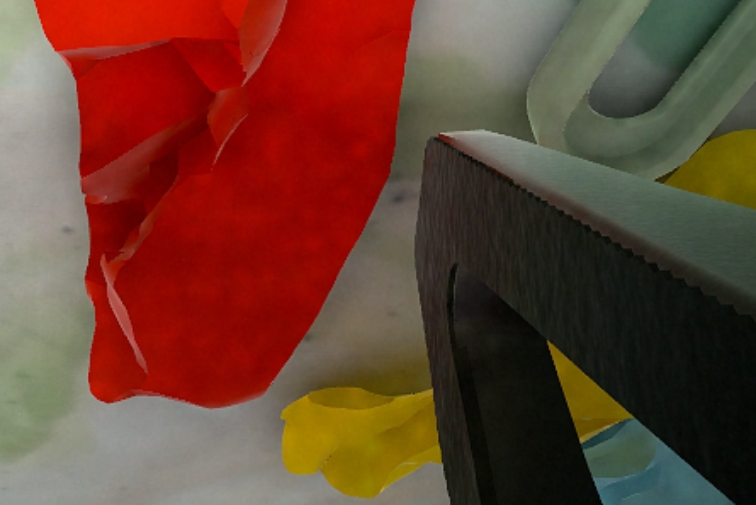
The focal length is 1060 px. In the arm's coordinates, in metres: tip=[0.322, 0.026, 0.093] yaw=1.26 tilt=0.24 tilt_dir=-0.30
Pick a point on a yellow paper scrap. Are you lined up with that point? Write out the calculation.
Yellow paper scrap: at (318, 427)
Where the gripper would land: (188, 77)
Offset right in the picture ≈ 0.017 m
Offset up in the picture ≈ -0.065 m
Picture right, in the arm's axes = (cos(yaw), sin(yaw)) = (cos(1.26), sin(1.26)) = (0.306, 0.952)
Picture up, in the arm's axes = (-sin(yaw), cos(yaw)) = (-0.952, 0.306)
Move = offset right * picture right + offset up * picture up = 0.017 * (0.306, 0.952) + (-0.065) * (-0.952, 0.306) = (0.067, -0.004) m
New position = tip + move = (0.322, 0.026) + (0.067, -0.004) = (0.389, 0.022) m
Length of the move = sqrt(0.067^2 + (-0.004)^2) = 0.067 m
Lined up (within 0.02 m)? 0.067 >= 0.02, so no
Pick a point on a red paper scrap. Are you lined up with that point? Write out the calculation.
Red paper scrap: at (272, 67)
Where the gripper would land: (188, 77)
Offset right in the picture ≈ 0.008 m
Offset up in the picture ≈ 0.001 m
Picture right, in the arm's axes = (cos(yaw), sin(yaw)) = (cos(1.26), sin(1.26)) = (0.306, 0.952)
Picture up, in the arm's axes = (-sin(yaw), cos(yaw)) = (-0.952, 0.306)
Move = offset right * picture right + offset up * picture up = 0.008 * (0.306, 0.952) + 0.001 * (-0.952, 0.306) = (0.001, 0.008) m
New position = tip + move = (0.322, 0.026) + (0.001, 0.008) = (0.323, 0.034) m
Length of the move = sqrt(0.001^2 + 0.008^2) = 0.008 m
Lined up (within 0.02 m)? 0.008 < 0.02, so yes
